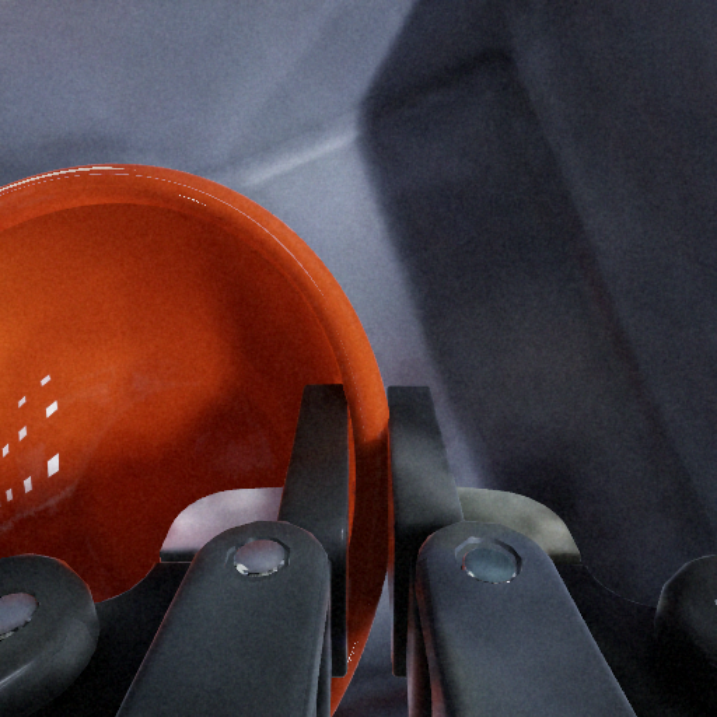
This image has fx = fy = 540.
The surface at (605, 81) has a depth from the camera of 10.2 cm.
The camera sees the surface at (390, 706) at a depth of 13.3 cm.
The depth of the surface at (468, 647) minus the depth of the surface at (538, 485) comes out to -9.7 cm.
